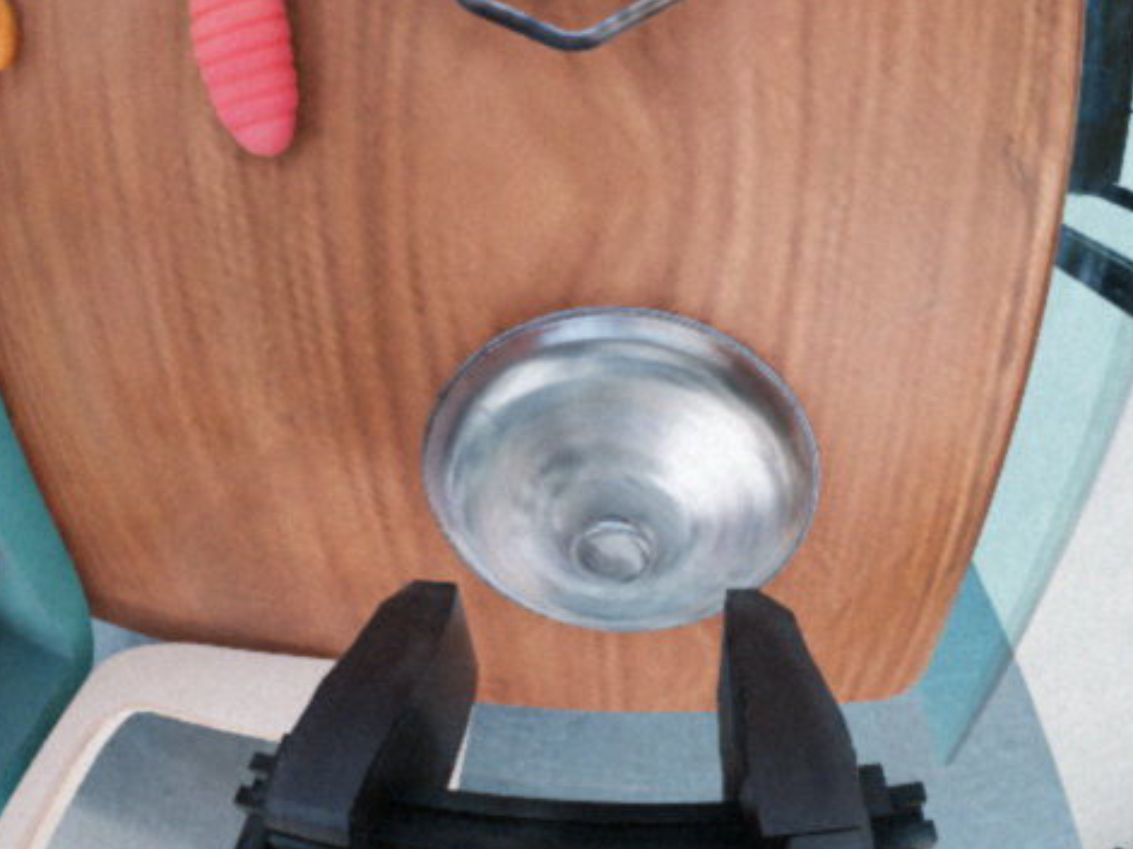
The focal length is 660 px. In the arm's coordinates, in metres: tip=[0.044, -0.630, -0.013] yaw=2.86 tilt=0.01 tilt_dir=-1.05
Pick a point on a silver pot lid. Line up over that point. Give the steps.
Silver pot lid: at (677, 506)
Going straight down, the gripper lands at: (602, 554)
Gap right in the picture ~ 0.016 m
Gap up in the picture ~ 0.007 m
Picture right, in the arm's axes = (cos(yaw), sin(yaw)) = (cos(2.86), sin(2.86)) = (-0.961, 0.278)
Picture up, in the arm's axes = (-sin(yaw), cos(yaw)) = (-0.278, -0.961)
Move = gap right * picture right + gap up * picture up = 0.016 * (-0.961, 0.278) + 0.007 * (-0.278, -0.961) = (-0.017, -0.002) m
Goal = tip + move = (0.044, -0.630) + (-0.017, -0.002) = (0.027, -0.632) m
Length of the move = sqrt((-0.017)**2 + (-0.002)**2) = 0.017 m
Already lined up (within 0.02 m)? 0.017 < 0.02, so yes
